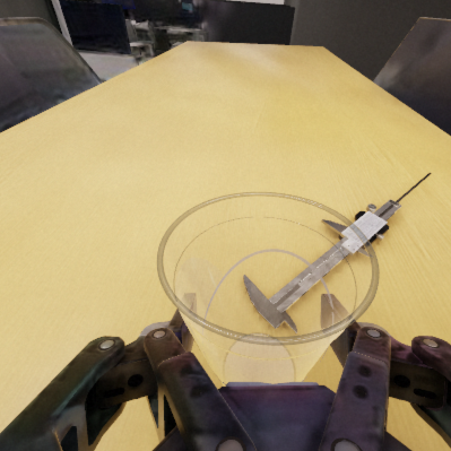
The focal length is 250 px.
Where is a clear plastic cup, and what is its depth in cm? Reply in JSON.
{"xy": [294, 261], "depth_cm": 15.4}
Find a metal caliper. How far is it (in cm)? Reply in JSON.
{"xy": [375, 223], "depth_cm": 29.1}
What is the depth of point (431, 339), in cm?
9.7
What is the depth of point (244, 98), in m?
0.686
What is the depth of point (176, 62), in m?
1.010
